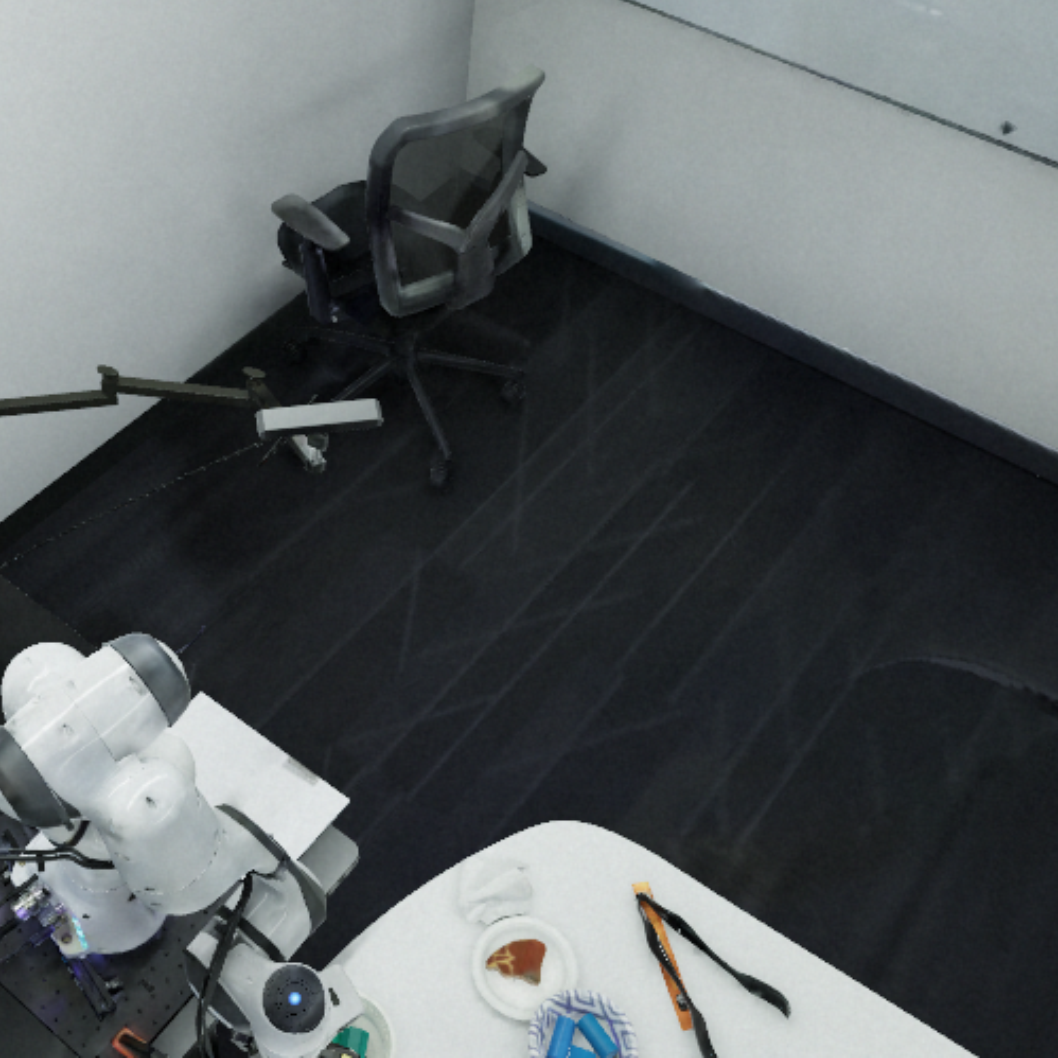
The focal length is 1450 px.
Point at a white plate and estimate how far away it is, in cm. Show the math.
Pixel: (518, 1003)
Opposite edges: (481, 993), (563, 935)
Size in pixels = sqrt((563 - 481)^2 + (993 - 935)^2) = 100 px
True size: about 15.1 cm
Distance = focal length * true size / size in pixels = 1450 * 15.1 / 100 = 218.9 cm
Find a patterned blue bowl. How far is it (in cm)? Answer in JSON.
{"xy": [609, 1014], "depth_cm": 203.7}
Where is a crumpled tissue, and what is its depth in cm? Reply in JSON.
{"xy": [512, 876], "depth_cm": 215.9}
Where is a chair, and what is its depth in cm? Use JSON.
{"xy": [340, 242], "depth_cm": 335.5}
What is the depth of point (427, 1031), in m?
2.038
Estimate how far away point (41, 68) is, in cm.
294.9
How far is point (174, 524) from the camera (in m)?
3.673
